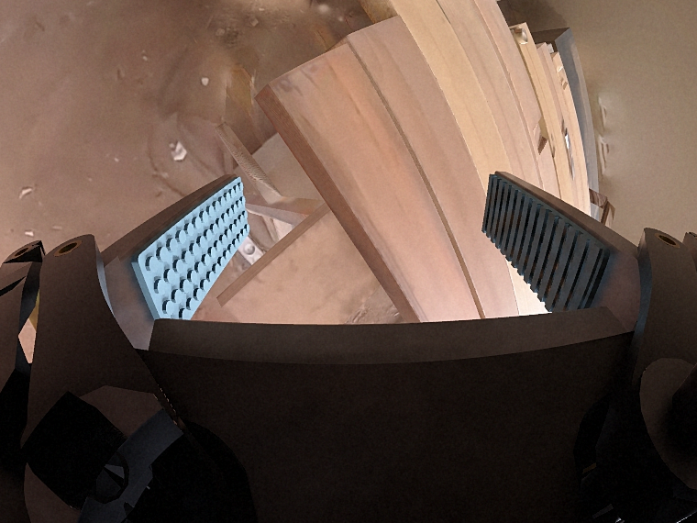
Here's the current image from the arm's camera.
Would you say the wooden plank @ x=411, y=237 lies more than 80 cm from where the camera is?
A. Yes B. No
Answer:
B
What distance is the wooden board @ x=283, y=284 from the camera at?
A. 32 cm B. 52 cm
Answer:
A
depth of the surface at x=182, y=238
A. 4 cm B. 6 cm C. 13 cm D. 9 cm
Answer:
B
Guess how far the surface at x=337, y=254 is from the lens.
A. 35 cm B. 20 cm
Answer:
A
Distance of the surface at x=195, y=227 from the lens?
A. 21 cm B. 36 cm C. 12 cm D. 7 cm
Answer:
D
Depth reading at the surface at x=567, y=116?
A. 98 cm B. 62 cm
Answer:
B
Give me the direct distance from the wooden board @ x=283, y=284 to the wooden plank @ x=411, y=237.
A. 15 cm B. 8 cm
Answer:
A
